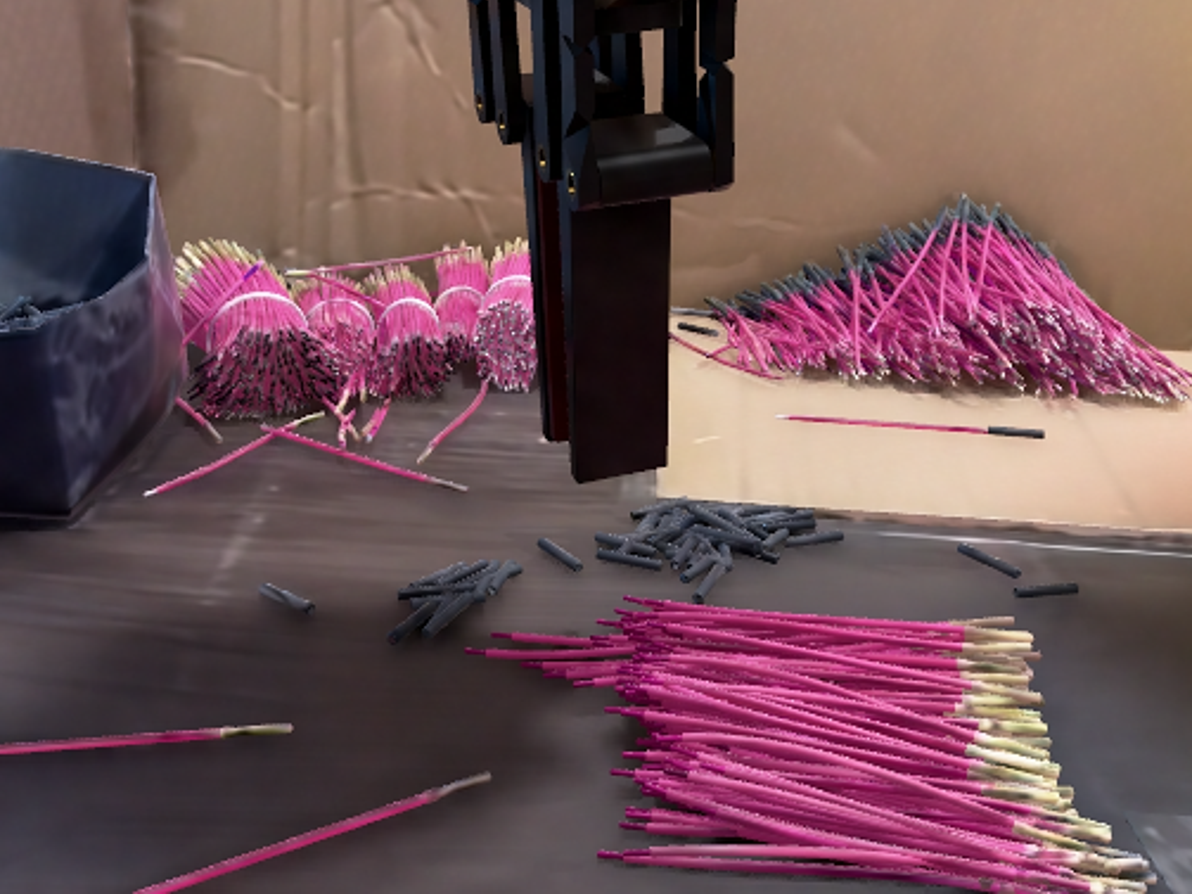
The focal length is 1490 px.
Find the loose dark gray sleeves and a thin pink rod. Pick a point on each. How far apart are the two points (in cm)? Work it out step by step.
Loose dark gray sleeves: pixel (759, 522), depth ~ 46.0 cm
Thin pink rod: pixel (1029, 695), depth ~ 33.2 cm
Offset in the image plane ~ 5.6 cm
Depth offset = 46.0 - 33.2 = 12.8 cm
Total distance = sqrt(offset in the image plane**2 + depth offset**2) = sqrt(5.6**2 + 12.8**2) = 14.0 cm
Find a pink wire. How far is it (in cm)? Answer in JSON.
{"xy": [328, 831], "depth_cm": 30.5}
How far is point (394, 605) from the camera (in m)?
0.406
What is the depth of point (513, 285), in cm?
61.8
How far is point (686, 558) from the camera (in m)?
0.437
